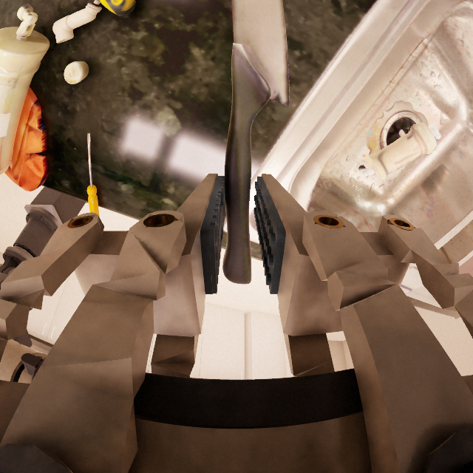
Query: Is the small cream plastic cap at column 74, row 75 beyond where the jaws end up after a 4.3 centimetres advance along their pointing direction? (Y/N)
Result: Y
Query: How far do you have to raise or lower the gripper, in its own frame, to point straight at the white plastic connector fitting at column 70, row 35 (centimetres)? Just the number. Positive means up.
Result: 13.5
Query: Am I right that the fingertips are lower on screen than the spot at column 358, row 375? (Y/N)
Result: N
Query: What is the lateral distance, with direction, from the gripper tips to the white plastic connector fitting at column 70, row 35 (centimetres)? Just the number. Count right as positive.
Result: -14.4
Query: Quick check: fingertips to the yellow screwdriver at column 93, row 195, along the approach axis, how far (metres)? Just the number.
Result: 0.140
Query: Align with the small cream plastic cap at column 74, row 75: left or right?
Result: left
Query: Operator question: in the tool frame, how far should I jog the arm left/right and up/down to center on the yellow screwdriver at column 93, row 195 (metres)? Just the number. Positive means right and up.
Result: -0.175, -0.037
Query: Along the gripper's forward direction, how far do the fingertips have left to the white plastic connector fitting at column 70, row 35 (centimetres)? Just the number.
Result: 7.9
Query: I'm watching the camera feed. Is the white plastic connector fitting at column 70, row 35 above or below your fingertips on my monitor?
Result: above
